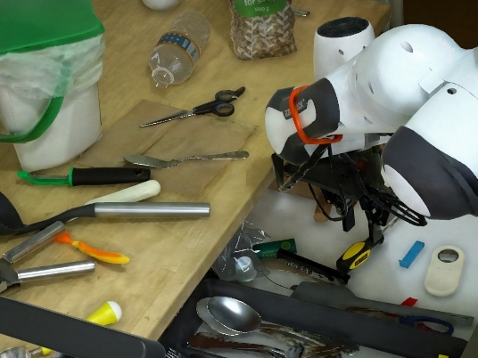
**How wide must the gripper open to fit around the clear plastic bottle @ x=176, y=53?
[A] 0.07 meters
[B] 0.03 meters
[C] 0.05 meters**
[A] 0.07 meters

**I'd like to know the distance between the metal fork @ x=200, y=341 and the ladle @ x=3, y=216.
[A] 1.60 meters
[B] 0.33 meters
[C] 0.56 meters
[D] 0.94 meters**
[B] 0.33 meters

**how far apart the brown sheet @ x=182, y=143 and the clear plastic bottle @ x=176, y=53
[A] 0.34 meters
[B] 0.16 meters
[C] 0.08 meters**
[B] 0.16 meters

